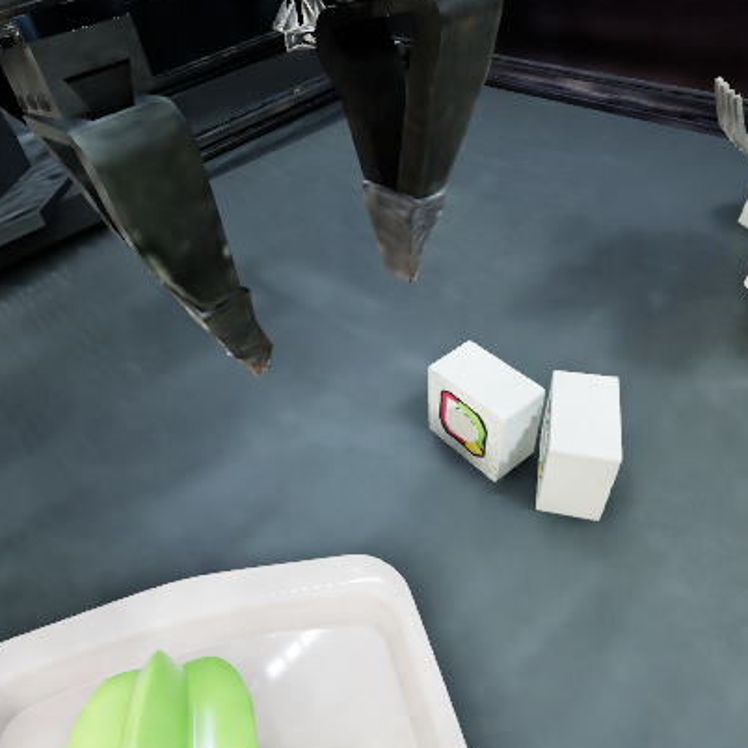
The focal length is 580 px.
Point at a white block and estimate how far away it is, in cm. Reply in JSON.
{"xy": [579, 469], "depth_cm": 19.0}
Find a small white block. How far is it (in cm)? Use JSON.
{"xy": [510, 408], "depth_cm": 20.1}
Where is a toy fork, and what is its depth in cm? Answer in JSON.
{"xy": [735, 133], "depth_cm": 21.8}
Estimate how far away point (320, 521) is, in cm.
22.3
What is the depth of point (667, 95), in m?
0.398
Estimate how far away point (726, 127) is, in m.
0.223
